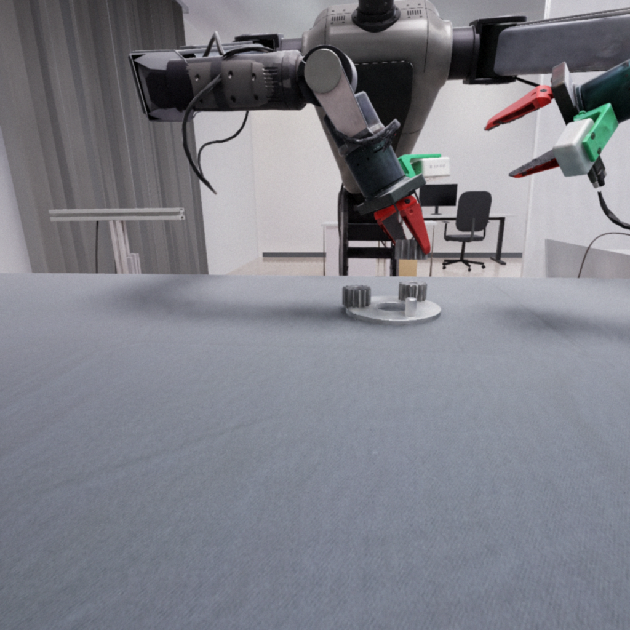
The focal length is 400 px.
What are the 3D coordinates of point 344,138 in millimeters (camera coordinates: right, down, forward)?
(34, -205, 466)

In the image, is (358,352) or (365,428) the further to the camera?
(358,352)

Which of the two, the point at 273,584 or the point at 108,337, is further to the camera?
the point at 108,337

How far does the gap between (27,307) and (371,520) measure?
678mm

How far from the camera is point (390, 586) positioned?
176 millimetres

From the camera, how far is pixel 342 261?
114.7 centimetres

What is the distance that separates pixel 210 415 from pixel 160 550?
5.02 inches

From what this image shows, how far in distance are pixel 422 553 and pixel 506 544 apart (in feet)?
0.138

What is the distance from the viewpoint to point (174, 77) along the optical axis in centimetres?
49.5

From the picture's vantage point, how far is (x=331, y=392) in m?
0.353

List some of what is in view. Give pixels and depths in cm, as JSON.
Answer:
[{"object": "planetary gear", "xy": [401, 248], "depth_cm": 52.9}, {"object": "silver carrier plate", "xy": [381, 317], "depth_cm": 54.0}]

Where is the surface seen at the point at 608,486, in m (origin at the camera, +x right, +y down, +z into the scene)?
(0.171, 0.100, 0.234)

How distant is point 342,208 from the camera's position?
1125 mm

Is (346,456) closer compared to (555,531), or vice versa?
(555,531)

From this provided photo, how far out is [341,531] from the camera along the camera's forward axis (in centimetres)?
20.6

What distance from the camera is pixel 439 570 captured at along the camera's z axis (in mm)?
184

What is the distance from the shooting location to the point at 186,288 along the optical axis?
78.1 centimetres

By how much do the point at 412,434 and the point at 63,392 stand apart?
0.305 meters
